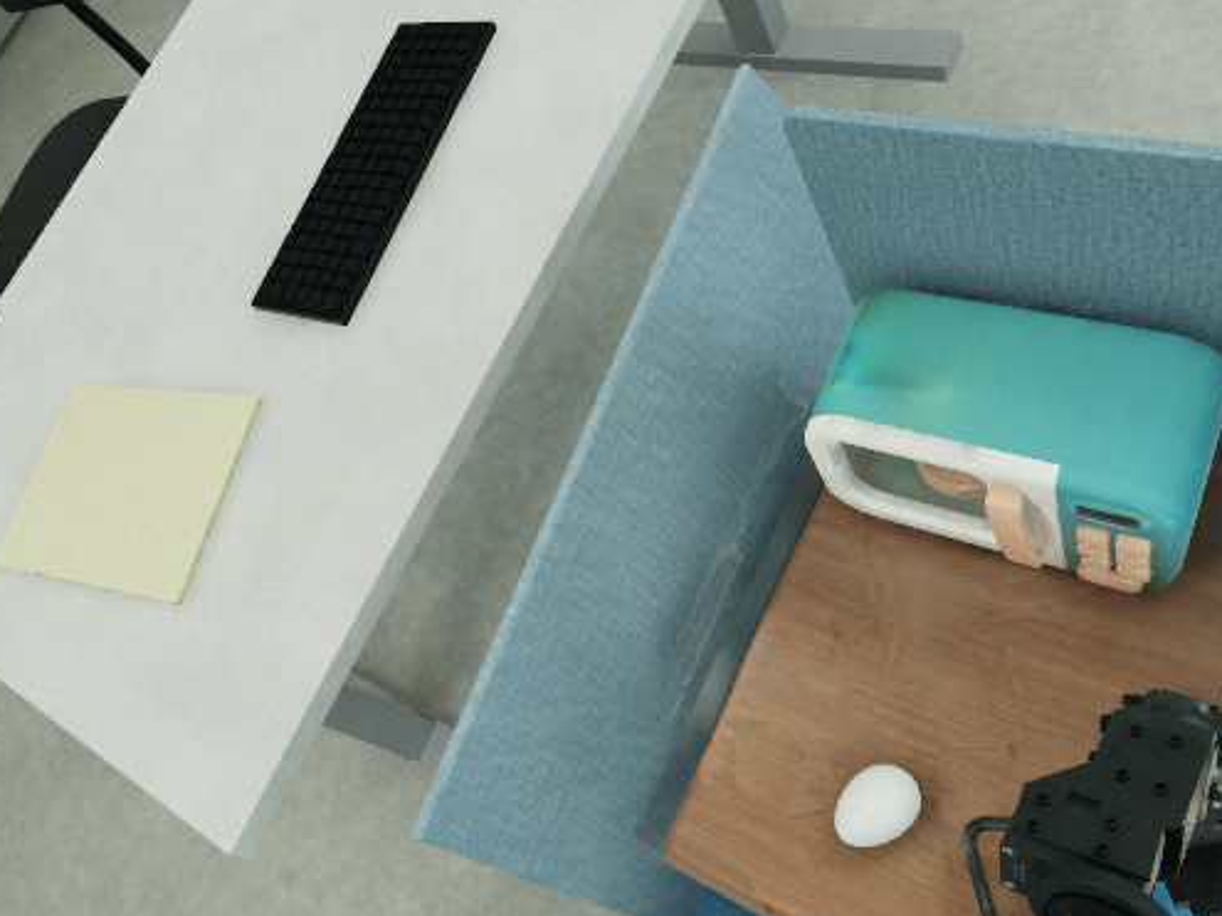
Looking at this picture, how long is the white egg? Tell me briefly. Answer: Roughly 5.8 cm at its longest.
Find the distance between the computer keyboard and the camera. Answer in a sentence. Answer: It's roughly 111.2 cm from the lens.
